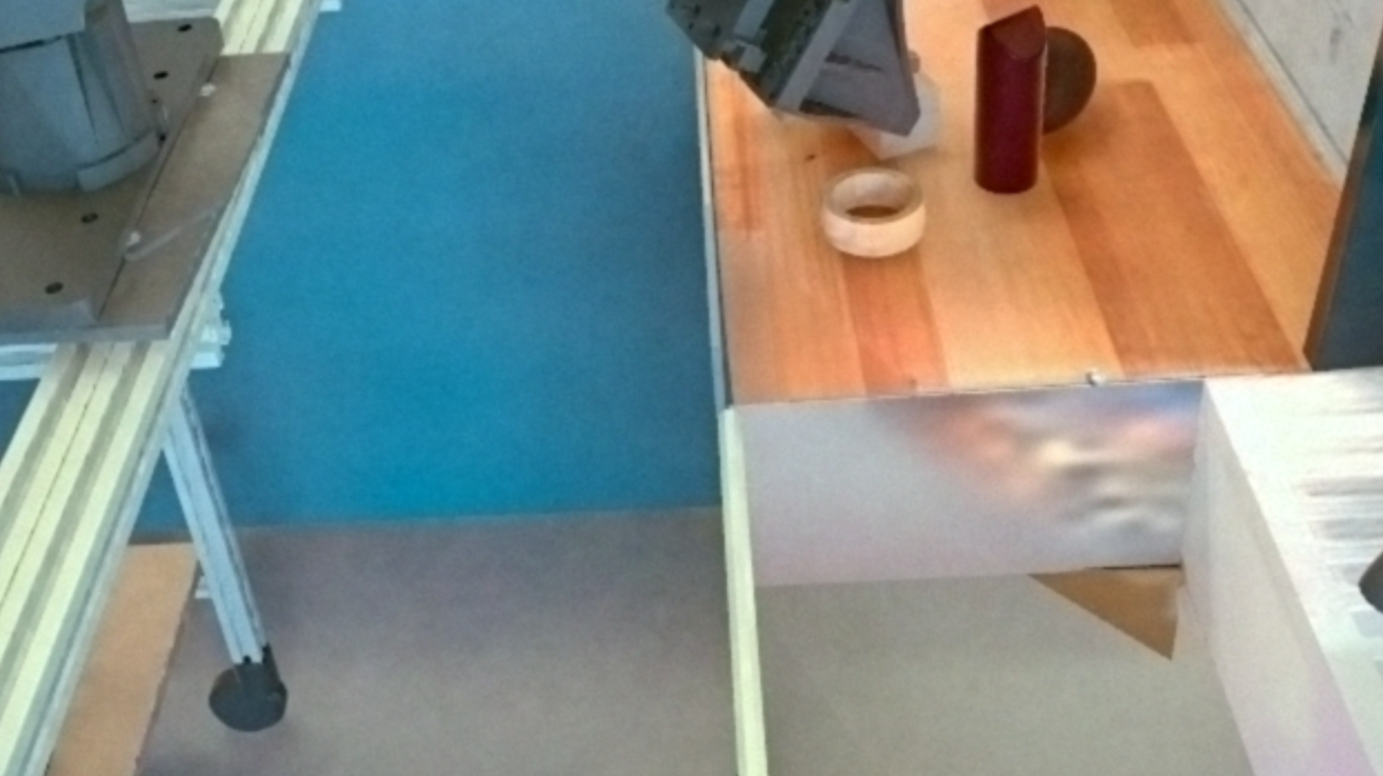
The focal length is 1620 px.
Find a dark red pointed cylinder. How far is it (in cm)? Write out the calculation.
Position in the image: (1012, 81)
Endpoints: (974, 97), (1042, 100)
Apparent size = sqrt((1042 - 974)^2 + (100 - 97)^2) = 68 px
Actual size: about 2.6 cm
Depth = focal length * actual size / apparent size = 1620 * 2.6 / 68 = 61.9 cm
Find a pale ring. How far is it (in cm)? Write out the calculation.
Position in the image: (912, 205)
Endpoints: (821, 211), (924, 211)
Apparent size = 924 - 821 = 103 px
Actual size: about 4.0 cm
Depth = focal length * actual size / apparent size = 1620 * 4.0 / 103 = 62.9 cm
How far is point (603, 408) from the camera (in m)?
1.228
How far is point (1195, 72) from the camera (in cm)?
72.9
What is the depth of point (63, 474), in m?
0.488
